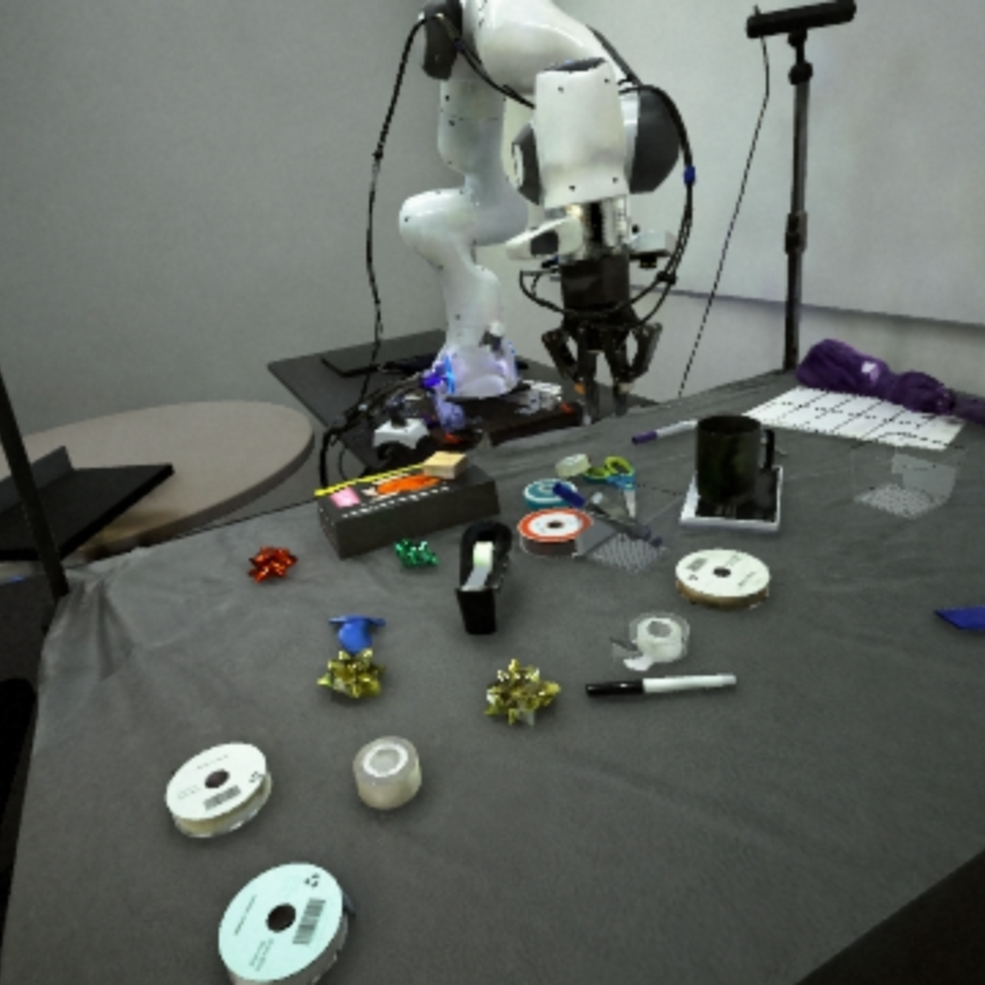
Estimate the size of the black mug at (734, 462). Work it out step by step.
True size ~ 12.9 cm
Edges: (734, 415), (734, 506)
Apparent size = 506 - 415 = 91 px
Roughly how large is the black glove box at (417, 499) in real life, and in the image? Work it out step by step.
True size ~ 26.0 cm
Edges: (320, 527), (492, 478)
Apparent size = sqrt((492 - 320)**2 + (527 - 478)**2) = 179 px
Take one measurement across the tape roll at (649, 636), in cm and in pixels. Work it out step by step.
True size ~ 7.5 cm
Edges: (610, 642), (688, 642)
Apparent size = 688 - 610 = 78 px
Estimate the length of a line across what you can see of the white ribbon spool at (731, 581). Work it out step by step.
True size ~ 9.8 cm
Edges: (676, 581), (768, 581)
Apparent size = 768 - 676 = 92 px
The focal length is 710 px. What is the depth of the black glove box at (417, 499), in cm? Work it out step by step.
Depth = focal length * true size / apparent size = 710 * 26.0 / 179 = 103.1 cm
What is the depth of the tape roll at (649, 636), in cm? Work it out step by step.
Depth = focal length * true size / apparent size = 710 * 7.5 / 78 = 68.3 cm
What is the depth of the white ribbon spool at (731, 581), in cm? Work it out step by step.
Depth = focal length * true size / apparent size = 710 * 9.8 / 92 = 75.6 cm
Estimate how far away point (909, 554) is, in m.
0.83
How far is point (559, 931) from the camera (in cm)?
46.5
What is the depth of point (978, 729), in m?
0.58
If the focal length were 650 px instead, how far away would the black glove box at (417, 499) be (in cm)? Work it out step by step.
Depth = focal length * true size / apparent size = 650 * 26.0 / 179 = 94.4 cm
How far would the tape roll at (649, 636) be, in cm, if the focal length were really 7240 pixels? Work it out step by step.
Depth = focal length * true size / apparent size = 7240 * 7.5 / 78 = 696.2 cm
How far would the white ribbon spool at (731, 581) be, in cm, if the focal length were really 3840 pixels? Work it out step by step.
Depth = focal length * true size / apparent size = 3840 * 9.8 / 92 = 409.0 cm
